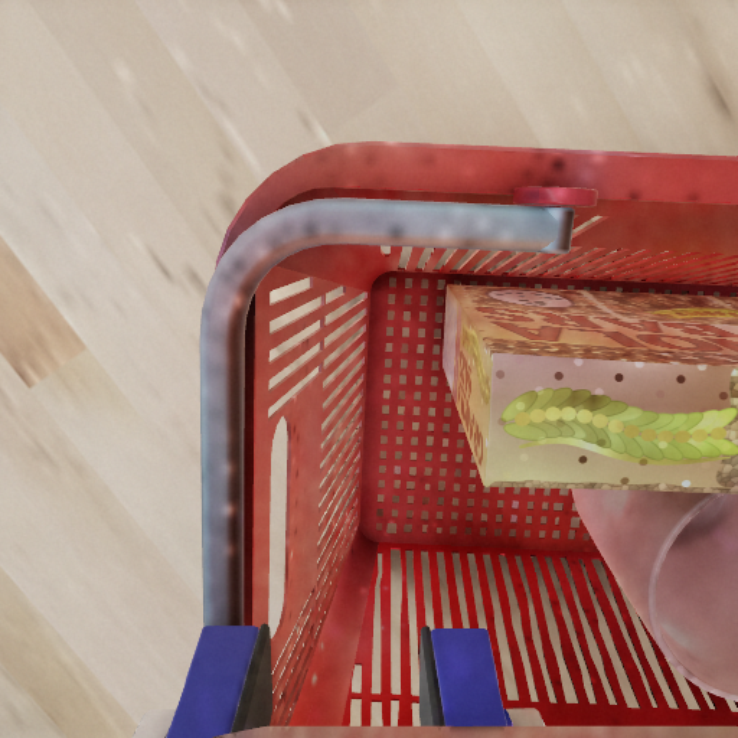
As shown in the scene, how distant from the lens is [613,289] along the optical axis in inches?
10.95

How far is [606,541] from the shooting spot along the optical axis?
0.780ft

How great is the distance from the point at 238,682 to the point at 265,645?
0.040 feet

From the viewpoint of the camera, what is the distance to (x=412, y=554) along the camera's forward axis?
0.300m

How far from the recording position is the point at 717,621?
0.244 metres

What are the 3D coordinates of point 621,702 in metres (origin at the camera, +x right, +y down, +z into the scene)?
(0.089, 0.117, 0.233)

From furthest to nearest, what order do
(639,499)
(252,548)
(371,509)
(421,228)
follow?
(371,509) → (639,499) → (252,548) → (421,228)

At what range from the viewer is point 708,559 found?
27.8cm

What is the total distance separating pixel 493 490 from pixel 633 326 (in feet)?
0.372

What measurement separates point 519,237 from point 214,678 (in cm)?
9.6

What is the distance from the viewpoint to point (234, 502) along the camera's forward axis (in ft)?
0.473

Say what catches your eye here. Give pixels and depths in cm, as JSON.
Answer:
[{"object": "red shopping basket", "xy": [523, 190], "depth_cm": 12.9}]

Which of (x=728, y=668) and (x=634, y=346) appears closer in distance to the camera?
(x=634, y=346)

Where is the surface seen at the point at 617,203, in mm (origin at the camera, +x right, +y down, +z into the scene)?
(53, -35, 141)

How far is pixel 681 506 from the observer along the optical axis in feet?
0.647

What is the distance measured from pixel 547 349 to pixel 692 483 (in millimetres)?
49

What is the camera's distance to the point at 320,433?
0.213 m

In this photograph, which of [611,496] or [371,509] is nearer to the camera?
[611,496]
